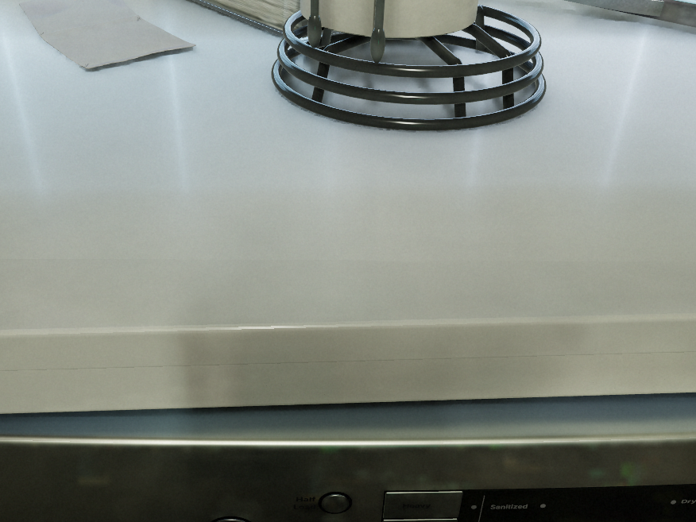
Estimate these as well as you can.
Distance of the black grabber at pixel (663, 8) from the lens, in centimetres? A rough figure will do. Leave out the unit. 55
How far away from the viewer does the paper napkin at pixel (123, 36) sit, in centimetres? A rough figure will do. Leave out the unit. 49
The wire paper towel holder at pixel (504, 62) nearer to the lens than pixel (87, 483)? no
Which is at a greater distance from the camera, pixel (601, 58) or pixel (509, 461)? pixel (601, 58)
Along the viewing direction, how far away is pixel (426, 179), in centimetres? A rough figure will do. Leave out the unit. 33
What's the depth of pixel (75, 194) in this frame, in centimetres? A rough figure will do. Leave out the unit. 31
